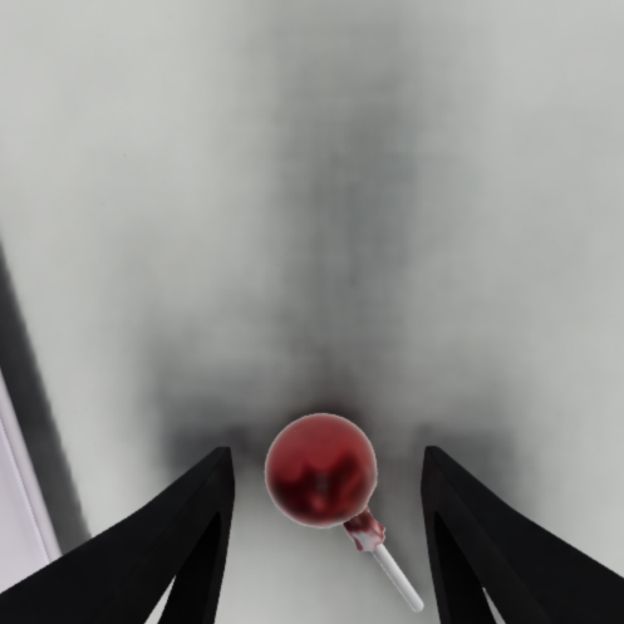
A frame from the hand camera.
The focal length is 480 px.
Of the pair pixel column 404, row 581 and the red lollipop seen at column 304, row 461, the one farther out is pixel column 404, row 581.
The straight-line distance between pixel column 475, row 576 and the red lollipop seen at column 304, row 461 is 4.2 cm.
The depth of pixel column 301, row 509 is 10.4 cm.
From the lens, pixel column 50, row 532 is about 12.3 cm away.
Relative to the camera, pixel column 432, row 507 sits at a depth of 9.9 cm.
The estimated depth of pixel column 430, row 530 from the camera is 10.1 cm.
